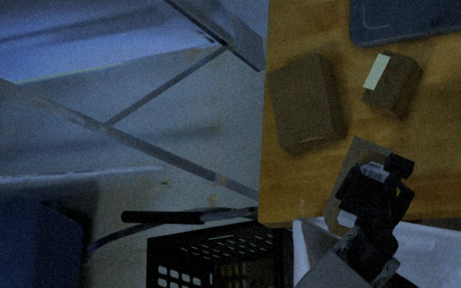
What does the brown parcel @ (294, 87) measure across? 0.14 meters
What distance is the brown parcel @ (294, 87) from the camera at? 1.83 meters
